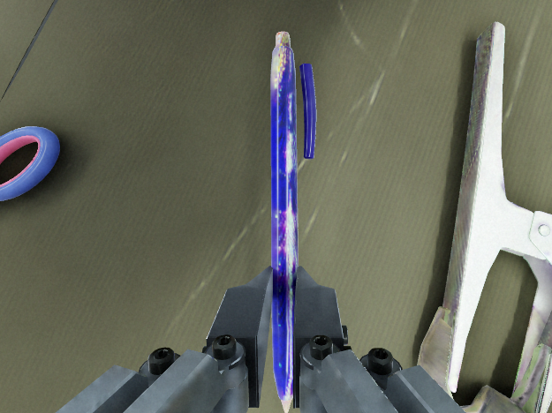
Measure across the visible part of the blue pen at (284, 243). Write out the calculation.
Physical span: about 15.3 cm
Endpoints: (283, 31), (285, 412)
Apparent span = sqrt((285 - 283)^2 + (412 - 31)^2) = 381 px
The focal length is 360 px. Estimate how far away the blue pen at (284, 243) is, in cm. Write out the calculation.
Depth = focal length * physical span / apparent span = 360 * 15.3 / 381 = 14.5 cm
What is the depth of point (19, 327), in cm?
19.4
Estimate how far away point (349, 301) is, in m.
0.199
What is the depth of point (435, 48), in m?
0.222
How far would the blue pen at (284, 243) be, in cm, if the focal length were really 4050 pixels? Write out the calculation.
Depth = focal length * physical span / apparent span = 4050 * 15.3 / 381 = 162.6 cm
